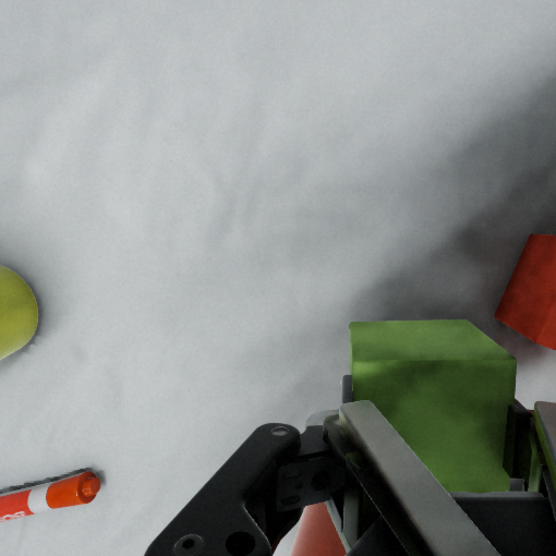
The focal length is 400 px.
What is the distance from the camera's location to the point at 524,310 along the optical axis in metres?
0.19

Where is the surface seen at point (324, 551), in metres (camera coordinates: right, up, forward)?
(0.024, -0.126, 0.177)

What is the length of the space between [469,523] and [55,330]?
0.27 meters

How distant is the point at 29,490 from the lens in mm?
278

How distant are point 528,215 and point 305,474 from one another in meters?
0.20

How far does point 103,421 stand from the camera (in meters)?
0.28

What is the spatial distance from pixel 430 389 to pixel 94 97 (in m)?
0.24

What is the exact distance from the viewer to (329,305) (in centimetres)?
24.1

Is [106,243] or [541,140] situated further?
[106,243]

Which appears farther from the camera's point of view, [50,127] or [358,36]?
[50,127]

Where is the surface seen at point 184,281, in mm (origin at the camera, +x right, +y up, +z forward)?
(-53, -3, 254)

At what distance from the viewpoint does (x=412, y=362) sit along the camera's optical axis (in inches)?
4.93

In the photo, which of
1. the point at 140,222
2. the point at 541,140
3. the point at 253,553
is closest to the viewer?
the point at 253,553

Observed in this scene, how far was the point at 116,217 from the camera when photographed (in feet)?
0.84

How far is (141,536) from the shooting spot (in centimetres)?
28.4

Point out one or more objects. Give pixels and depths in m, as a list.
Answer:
- red marker [0,511]: 0.276 m

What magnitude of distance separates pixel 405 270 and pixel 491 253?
2.02 inches

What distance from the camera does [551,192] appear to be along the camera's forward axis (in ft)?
0.69
